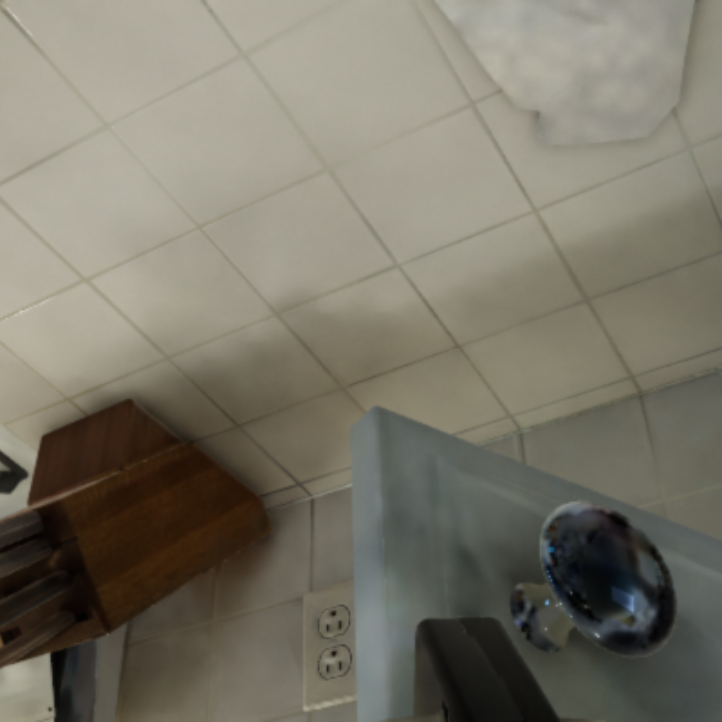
Q: Robot, how far up or down in your own frame do you need to shift to line up with the spot at pixel (694, 679), in centimeters? Format: JSON Use signs: + is up.
A: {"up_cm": -3.1}
Q: alignment move for the spot at pixel (372, 536), in centimeters? Format: JSON Count right and up as positive.
A: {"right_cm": -0.7, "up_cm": 0.2}
Q: Which side of the fingers is the spot at pixel (694, 679) on, and how far over, in centimeters? Format: JSON Use signs: + is right.
A: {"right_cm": 6.3}
Q: how much left or right till im lined up with the spot at pixel (688, 636)
Use centimeters. Format: JSON Positive means right.
A: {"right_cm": 6.5}
Q: Project the fingertip-to-spot at pixel (372, 536) vector onto the approach axis: how long is it, in centimeters? Format: JSON
A: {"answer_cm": 5.8}
